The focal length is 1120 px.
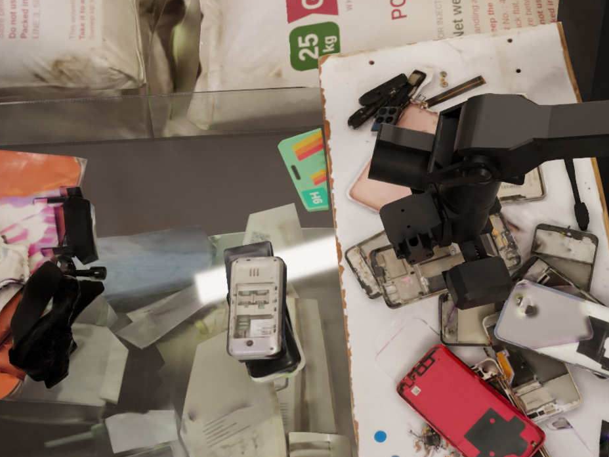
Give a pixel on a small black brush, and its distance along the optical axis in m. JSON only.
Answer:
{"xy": [580, 207], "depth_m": 1.316}

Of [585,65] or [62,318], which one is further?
[585,65]

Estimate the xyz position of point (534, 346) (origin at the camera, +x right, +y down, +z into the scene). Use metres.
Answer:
(0.254, 0.130, 1.232)

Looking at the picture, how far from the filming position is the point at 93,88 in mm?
2078

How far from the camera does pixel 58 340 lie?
132.3 cm

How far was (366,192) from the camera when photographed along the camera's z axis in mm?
1373

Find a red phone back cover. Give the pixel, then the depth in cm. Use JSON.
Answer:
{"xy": [460, 408], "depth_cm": 122.7}

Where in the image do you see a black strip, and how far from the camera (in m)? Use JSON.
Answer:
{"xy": [605, 433], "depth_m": 1.202}

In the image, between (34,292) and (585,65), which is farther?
(585,65)

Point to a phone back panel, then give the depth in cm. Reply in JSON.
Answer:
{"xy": [545, 322], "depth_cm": 124.4}

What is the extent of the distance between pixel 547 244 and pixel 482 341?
0.471 feet

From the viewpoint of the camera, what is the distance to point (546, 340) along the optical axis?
123.4 cm

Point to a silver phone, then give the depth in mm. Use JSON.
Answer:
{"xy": [257, 302], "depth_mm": 1287}

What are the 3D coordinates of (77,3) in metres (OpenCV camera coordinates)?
(-0.413, -0.409, 2.035)

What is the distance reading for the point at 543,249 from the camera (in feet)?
4.288

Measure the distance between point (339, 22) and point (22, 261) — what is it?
0.795 metres

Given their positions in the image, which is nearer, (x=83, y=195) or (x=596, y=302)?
(x=596, y=302)

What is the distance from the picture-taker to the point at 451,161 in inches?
41.61

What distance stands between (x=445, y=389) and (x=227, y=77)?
36.37 inches

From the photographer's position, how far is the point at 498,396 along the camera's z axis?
1221 mm

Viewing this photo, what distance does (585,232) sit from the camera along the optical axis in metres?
1.308

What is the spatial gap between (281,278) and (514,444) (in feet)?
1.056
